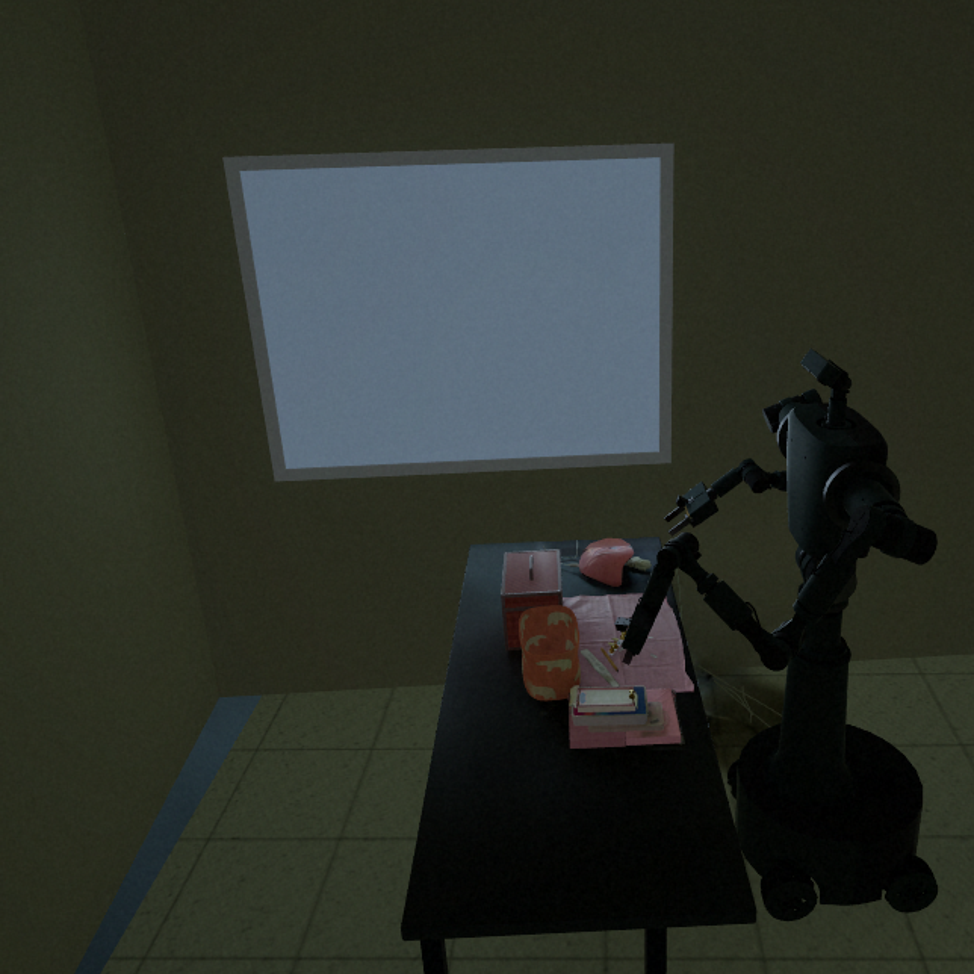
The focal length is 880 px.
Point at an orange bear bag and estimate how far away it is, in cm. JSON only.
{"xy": [554, 640], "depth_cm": 221.0}
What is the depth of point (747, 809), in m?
2.377
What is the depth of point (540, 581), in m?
2.228
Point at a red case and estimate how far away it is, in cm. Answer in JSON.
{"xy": [530, 569], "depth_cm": 223.6}
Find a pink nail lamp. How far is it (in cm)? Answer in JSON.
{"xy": [602, 563], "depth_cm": 251.4}
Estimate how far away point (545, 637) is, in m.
2.203
